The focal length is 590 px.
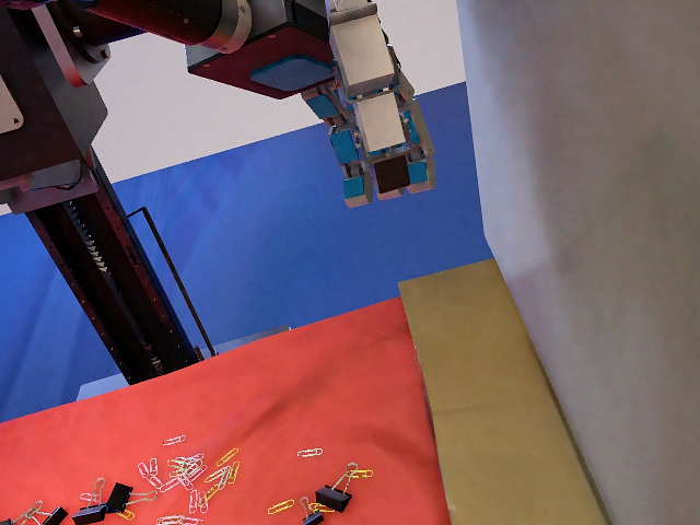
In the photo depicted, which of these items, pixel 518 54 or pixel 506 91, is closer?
pixel 518 54

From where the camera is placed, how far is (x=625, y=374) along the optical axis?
14.75 inches

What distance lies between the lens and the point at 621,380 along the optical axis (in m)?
0.383

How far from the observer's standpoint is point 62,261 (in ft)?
3.402

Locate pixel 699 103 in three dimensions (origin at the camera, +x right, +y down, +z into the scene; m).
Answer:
(0.132, -0.060, 0.223)

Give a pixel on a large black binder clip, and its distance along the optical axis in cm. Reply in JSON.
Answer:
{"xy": [334, 496], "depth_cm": 55.2}

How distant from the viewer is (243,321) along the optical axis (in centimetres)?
210.7

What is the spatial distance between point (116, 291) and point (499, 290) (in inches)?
27.95

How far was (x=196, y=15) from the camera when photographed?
36.0cm

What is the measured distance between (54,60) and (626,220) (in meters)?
0.664

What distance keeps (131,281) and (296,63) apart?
0.797 m

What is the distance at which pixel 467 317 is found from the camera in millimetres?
720

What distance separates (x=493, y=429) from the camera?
57.7 cm

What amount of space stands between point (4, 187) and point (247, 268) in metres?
1.686

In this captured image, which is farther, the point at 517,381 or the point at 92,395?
the point at 92,395

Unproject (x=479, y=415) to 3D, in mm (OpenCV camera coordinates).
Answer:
(131, 154, 594)

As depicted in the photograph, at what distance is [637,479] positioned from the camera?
1.292ft

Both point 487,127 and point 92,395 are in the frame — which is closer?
point 487,127
